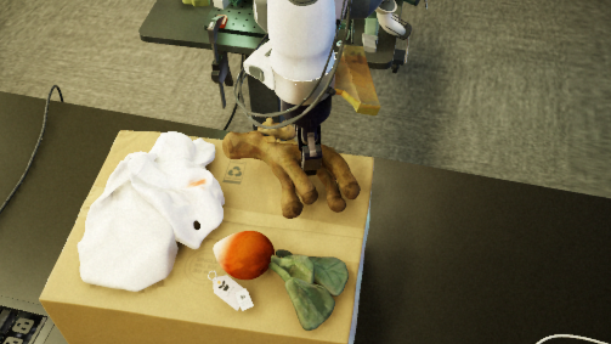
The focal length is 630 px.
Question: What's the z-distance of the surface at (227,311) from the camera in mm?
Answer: 900

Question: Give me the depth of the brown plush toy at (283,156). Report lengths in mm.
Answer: 983

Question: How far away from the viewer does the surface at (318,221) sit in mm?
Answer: 1000

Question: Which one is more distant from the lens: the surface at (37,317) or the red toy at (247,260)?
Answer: surface at (37,317)

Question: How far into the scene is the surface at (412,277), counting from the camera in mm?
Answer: 1232

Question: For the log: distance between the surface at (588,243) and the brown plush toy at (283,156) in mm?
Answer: 696

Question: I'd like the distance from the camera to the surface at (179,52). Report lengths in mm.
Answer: 2861

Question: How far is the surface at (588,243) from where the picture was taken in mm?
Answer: 1276

